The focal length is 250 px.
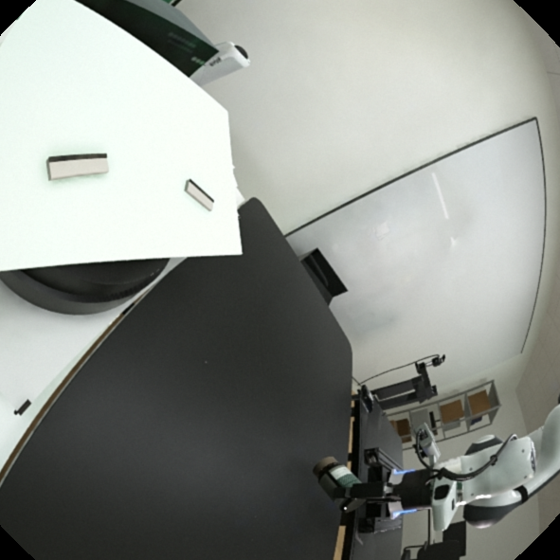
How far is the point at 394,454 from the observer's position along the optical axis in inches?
37.67

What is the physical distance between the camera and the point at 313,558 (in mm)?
304

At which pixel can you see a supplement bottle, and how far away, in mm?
[326,480], 362 mm

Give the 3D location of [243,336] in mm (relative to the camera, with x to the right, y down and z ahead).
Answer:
(-67, 106, 459)

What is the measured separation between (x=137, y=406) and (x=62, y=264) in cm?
21.3

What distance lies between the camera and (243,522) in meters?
0.258

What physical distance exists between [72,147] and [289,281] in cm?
64.0

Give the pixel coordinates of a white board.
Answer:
[70, 179]

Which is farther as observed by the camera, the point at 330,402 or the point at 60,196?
the point at 330,402

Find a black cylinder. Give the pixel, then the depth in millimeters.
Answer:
(68, 281), 115 millimeters

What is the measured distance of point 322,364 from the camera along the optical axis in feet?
2.280

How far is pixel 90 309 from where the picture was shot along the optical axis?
0.149 metres

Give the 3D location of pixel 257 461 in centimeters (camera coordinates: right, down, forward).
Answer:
(-3.6, 30.4, 34.7)

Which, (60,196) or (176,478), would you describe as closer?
(60,196)

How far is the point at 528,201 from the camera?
107.6 cm

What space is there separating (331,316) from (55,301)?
0.859 metres

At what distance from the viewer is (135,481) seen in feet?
0.611

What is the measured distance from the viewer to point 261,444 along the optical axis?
1.224 feet

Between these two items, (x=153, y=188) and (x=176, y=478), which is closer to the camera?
(x=153, y=188)

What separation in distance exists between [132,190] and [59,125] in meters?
0.074
